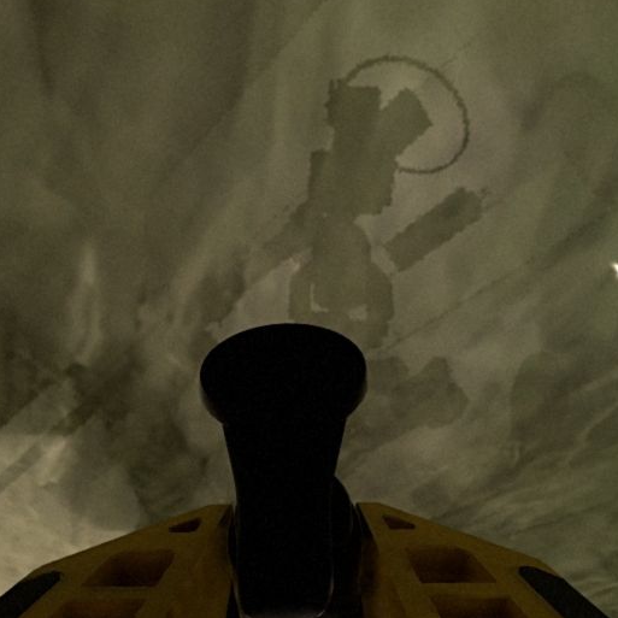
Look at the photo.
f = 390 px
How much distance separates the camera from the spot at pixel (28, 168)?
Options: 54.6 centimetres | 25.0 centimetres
25.0 centimetres
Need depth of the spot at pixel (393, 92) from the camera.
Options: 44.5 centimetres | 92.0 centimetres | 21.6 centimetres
21.6 centimetres
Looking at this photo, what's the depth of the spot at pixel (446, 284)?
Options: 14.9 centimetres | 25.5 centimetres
25.5 centimetres
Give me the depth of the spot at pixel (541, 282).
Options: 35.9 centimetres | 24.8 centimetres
24.8 centimetres
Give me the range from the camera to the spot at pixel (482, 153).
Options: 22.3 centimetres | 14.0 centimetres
22.3 centimetres
